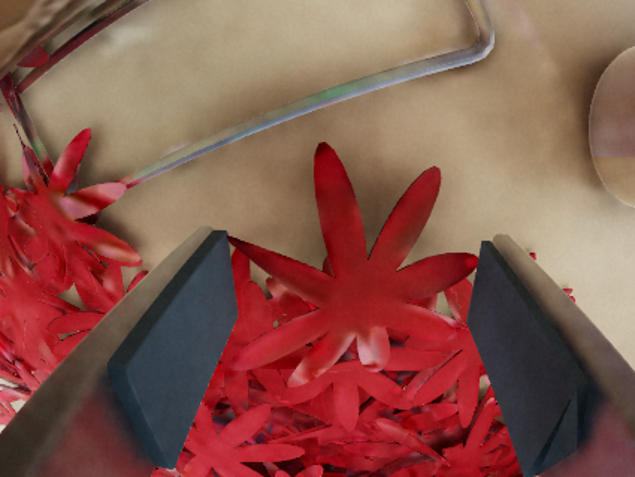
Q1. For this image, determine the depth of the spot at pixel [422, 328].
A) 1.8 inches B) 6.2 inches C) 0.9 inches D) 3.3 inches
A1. D

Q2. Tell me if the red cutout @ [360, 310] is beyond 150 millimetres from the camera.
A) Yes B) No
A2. B

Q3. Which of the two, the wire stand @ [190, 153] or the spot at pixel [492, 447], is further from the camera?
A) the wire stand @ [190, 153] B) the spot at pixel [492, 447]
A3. B

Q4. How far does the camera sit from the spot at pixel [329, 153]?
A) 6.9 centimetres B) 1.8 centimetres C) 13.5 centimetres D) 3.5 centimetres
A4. A

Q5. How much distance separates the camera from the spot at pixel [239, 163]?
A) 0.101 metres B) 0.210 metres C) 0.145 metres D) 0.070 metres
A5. A

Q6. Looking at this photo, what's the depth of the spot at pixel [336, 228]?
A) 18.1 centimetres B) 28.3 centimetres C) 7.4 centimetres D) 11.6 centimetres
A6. C

